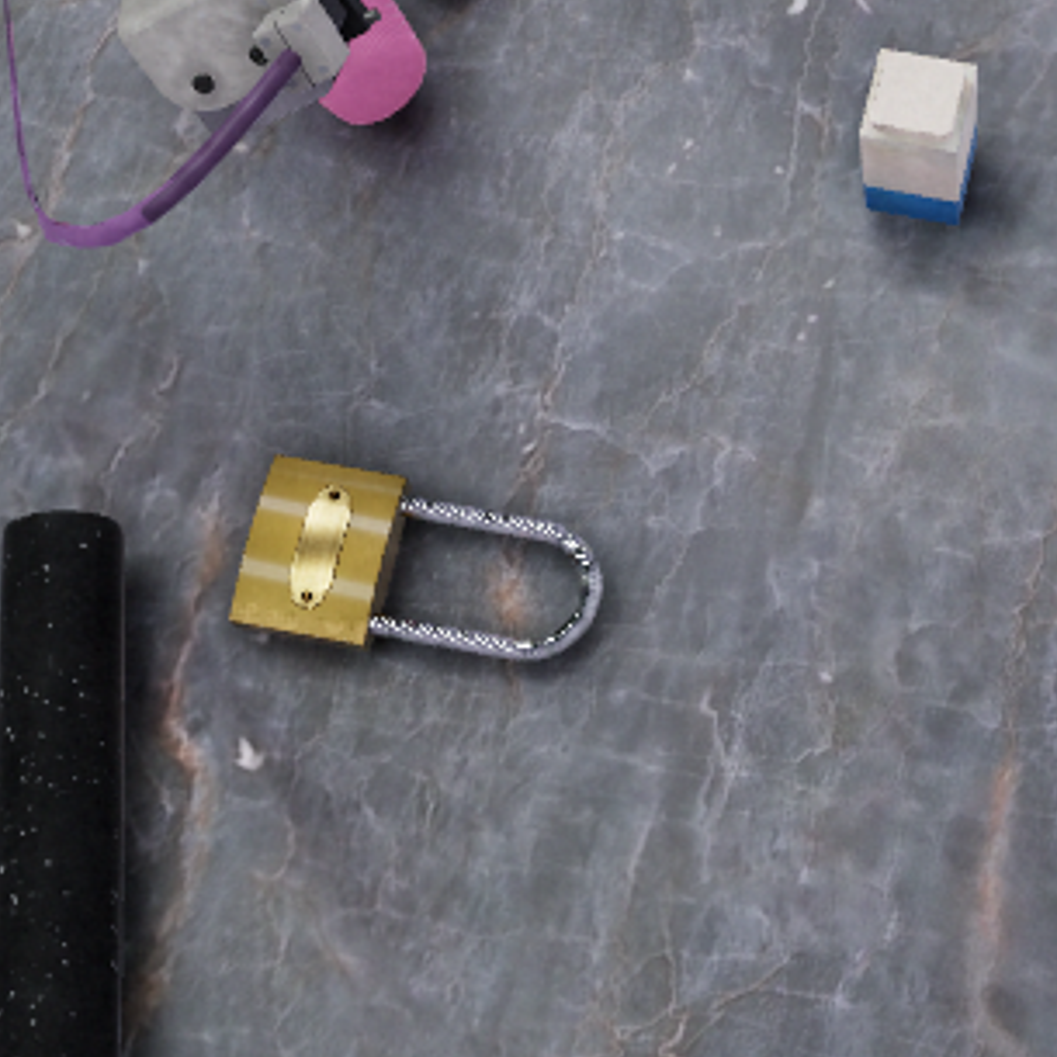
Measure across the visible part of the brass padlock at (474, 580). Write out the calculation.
True span ≈ 11.6 cm
Edge pixels: (246, 538), (598, 603)
Apparent span = √((598 − 246)² + (603 − 538)²) = 358 px
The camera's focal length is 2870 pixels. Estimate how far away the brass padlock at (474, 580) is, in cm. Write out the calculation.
Depth = focal length × true span / apparent span = 2870 × 11.6 / 358 = 93.0 cm
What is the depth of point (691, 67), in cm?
99.1
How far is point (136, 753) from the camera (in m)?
0.912
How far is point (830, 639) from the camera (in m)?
0.910
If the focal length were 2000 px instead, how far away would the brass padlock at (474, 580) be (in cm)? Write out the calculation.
Depth = focal length × true span / apparent span = 2000 × 11.6 / 358 = 64.8 cm
